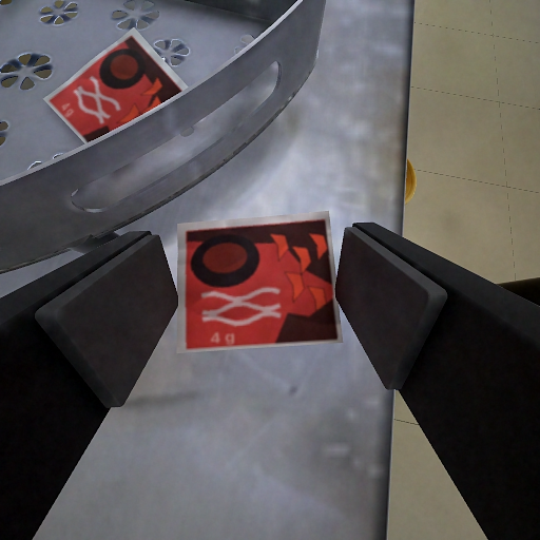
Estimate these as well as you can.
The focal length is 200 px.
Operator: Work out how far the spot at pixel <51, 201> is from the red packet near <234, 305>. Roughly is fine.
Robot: around 7 cm
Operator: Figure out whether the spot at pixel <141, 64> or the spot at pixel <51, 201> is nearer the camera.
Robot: the spot at pixel <51, 201>
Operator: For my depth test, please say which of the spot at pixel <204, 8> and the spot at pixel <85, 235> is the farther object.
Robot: the spot at pixel <204, 8>
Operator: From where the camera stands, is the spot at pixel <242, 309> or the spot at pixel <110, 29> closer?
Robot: the spot at pixel <242, 309>
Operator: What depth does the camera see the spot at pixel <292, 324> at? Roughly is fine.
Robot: around 7 cm
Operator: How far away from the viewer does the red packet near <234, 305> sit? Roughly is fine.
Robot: around 7 cm
